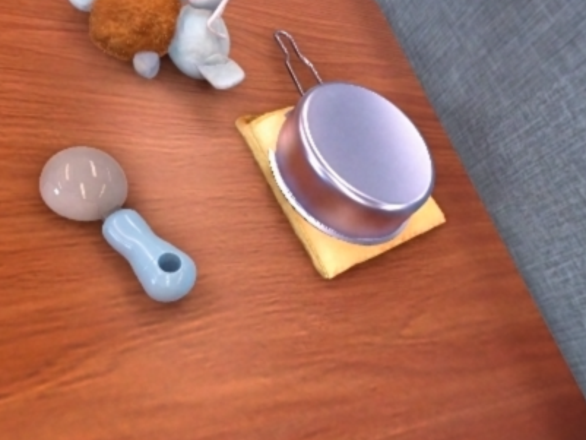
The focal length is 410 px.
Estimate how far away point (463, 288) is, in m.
0.250
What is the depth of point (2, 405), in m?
0.142
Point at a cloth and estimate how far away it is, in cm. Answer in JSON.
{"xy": [342, 255], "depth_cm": 21.7}
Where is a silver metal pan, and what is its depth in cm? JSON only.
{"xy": [371, 192], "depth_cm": 20.6}
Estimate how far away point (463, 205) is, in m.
0.286
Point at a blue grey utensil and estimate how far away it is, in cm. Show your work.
Location: (91, 181)
Edges: (52, 157), (194, 283)
Apparent size = sqrt((194 - 52)^2 + (283 - 157)^2) = 190 px
True size: about 7.8 cm
Distance = focal length * true size / apparent size = 410 * 7.8 / 190 = 16.8 cm
